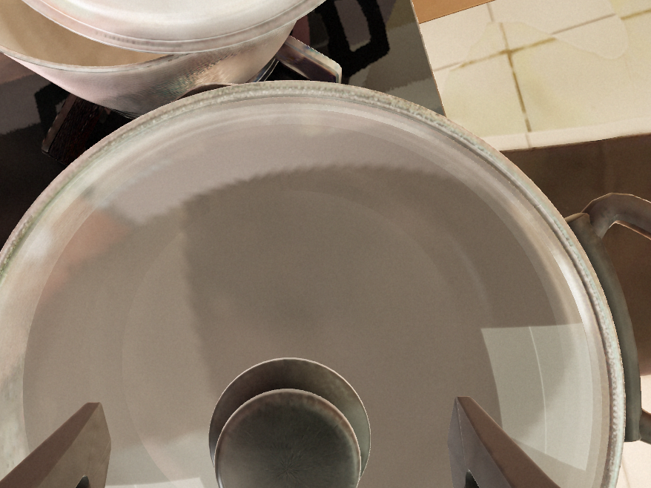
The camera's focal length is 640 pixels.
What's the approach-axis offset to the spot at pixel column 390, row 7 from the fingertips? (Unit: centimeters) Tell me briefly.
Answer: Around 30.0 cm forward.
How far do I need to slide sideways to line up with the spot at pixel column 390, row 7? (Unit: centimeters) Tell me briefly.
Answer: That's 5.8 cm right.
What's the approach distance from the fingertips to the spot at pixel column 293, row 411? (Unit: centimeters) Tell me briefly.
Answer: Close to 2.5 cm.
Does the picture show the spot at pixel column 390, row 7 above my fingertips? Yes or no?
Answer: Yes.
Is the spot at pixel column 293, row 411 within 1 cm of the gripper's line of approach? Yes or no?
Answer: no
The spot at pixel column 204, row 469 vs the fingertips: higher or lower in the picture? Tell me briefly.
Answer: In the picture, the spot at pixel column 204, row 469 appears lower than the fingertips.
